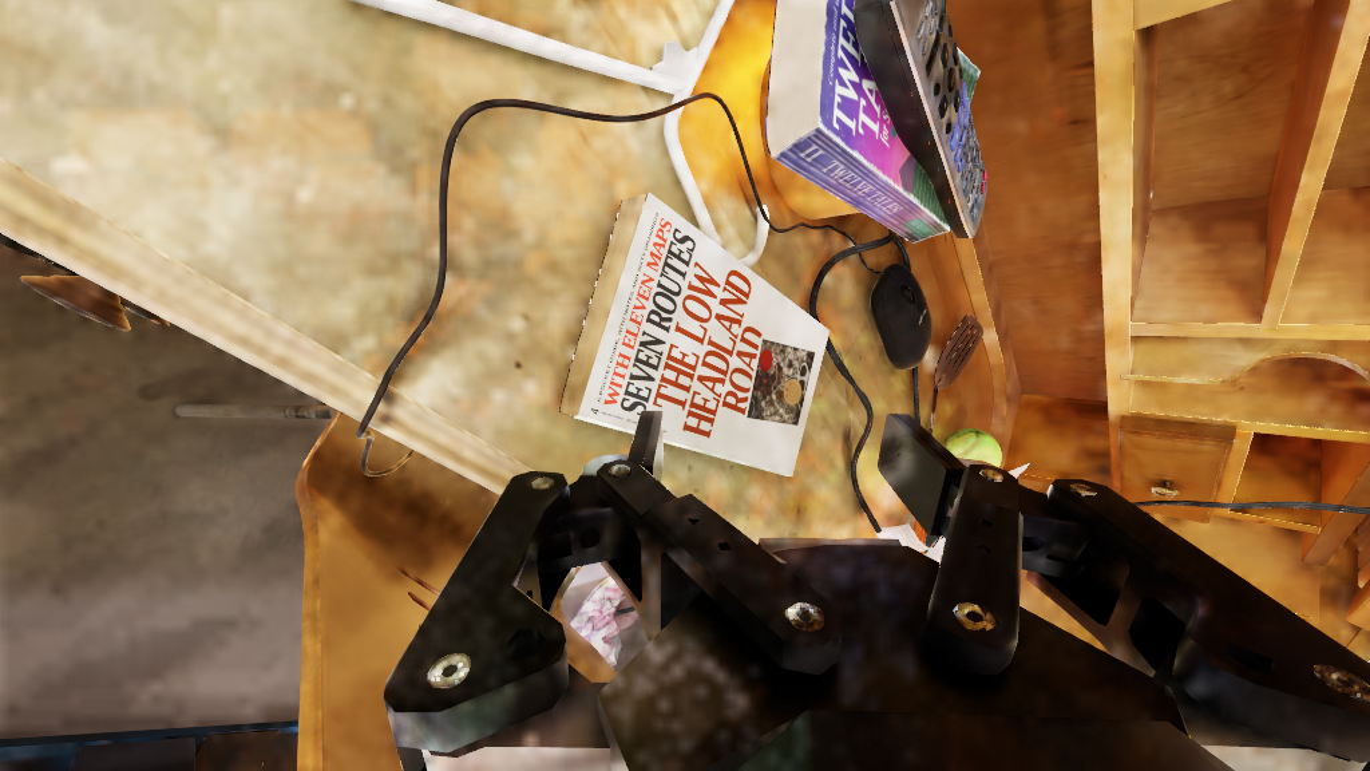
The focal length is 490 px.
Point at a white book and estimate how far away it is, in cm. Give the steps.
Pixel: (716, 323)
Opposite edges: (674, 445), (727, 251)
Size in pixels = √((727 - 674)² + (445 - 251)²) = 201 px
Actual size ≈ 10.5 cm
Distance from the camera = focal length · actual size / size in pixels = 490 · 10.5 / 201 = 25.6 cm
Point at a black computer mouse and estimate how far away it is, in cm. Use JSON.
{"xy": [899, 325], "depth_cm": 42.3}
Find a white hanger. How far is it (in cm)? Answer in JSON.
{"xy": [685, 71], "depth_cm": 24.9}
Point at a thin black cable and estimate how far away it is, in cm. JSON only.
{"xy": [395, 363], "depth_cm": 17.0}
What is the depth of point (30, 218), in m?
0.120
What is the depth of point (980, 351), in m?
0.671
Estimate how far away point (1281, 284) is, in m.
0.342
